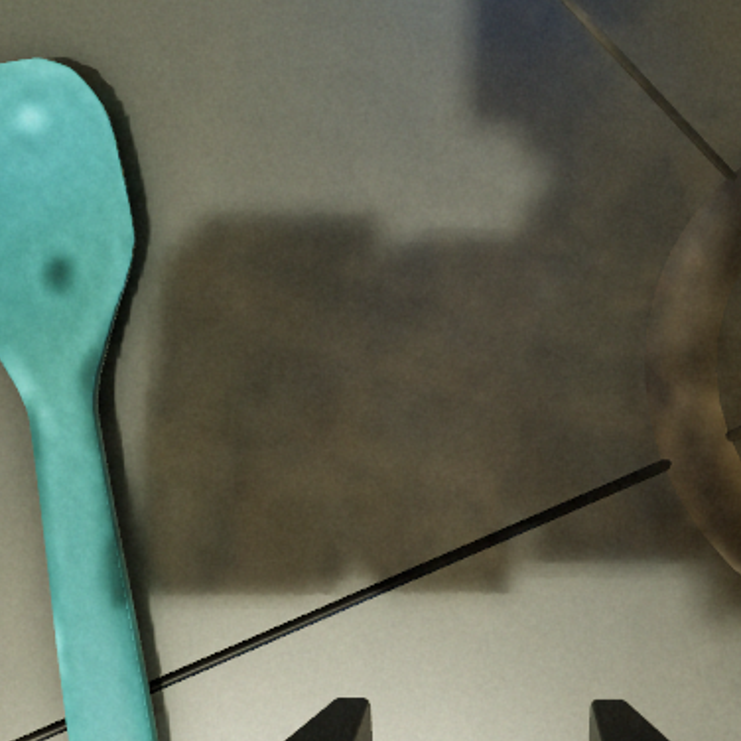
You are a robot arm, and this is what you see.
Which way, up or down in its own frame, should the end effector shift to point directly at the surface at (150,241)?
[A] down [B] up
B

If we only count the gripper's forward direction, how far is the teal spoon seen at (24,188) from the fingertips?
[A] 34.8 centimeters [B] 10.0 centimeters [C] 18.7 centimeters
B

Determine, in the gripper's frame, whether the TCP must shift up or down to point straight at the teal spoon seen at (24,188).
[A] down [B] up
B

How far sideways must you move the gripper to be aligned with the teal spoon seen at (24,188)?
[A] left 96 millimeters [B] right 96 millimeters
A

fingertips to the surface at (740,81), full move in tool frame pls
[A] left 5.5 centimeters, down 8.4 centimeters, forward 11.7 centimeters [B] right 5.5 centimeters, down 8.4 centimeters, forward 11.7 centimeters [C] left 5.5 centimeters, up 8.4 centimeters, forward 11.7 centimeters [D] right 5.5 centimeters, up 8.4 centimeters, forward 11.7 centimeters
D

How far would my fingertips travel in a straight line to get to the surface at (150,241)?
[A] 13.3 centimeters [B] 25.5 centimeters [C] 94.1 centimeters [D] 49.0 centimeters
A

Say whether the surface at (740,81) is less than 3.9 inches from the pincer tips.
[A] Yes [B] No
B

